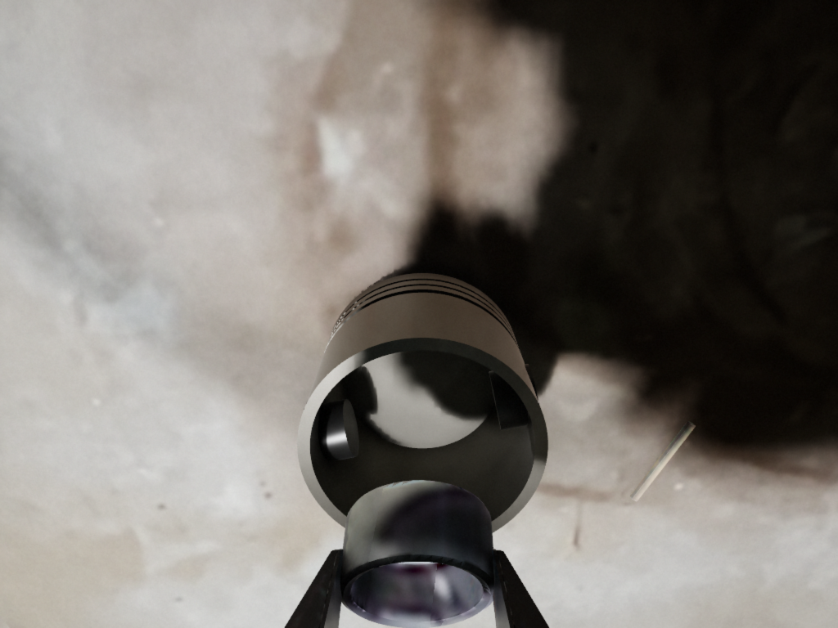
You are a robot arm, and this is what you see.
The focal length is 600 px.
Query: What lateral correction lines the TCP up with the matchstick?
Result: The horizontal offset in the image from the tool tip to the matchstick is 9 centimetres to the right.
Query: Would a 20 centimetres advance of the TCP along its approach vector fall short of the matchstick? Yes or no?
Result: No
